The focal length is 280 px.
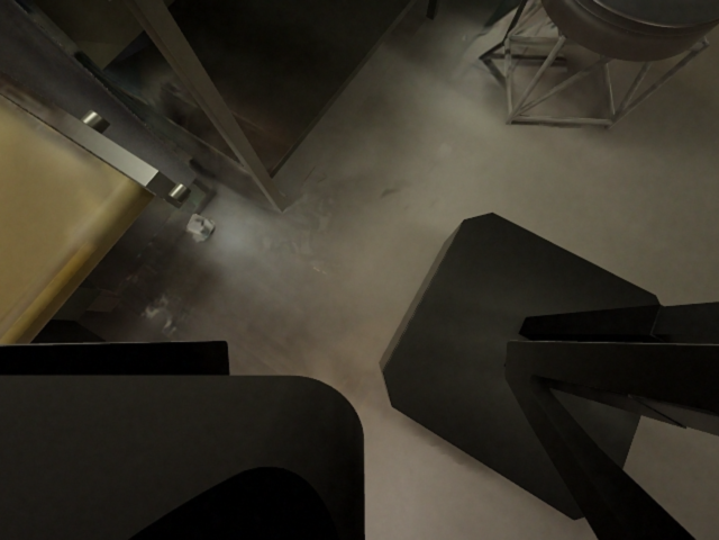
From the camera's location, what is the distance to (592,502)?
0.06 metres

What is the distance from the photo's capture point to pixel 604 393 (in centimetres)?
42.4

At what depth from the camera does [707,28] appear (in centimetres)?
70.1

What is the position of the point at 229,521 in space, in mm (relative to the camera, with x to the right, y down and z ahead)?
(-11, 22, 25)

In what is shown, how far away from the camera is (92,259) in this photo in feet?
0.97

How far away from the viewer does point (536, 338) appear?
68.5 cm

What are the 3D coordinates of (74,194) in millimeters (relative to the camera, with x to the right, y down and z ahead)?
(-291, -78, 293)

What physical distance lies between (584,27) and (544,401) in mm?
1121

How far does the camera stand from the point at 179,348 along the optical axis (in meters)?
0.07

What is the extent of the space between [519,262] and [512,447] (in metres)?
0.47

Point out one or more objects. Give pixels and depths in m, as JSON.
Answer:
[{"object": "metal stand", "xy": [565, 39], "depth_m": 0.809}]

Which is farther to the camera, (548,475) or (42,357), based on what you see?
(548,475)

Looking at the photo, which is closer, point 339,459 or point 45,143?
point 339,459

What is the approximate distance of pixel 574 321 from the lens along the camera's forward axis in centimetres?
55.4

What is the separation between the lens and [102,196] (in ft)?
0.96

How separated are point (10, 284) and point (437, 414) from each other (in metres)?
0.76

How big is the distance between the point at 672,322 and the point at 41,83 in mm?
1142

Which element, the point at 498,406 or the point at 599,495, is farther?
the point at 498,406
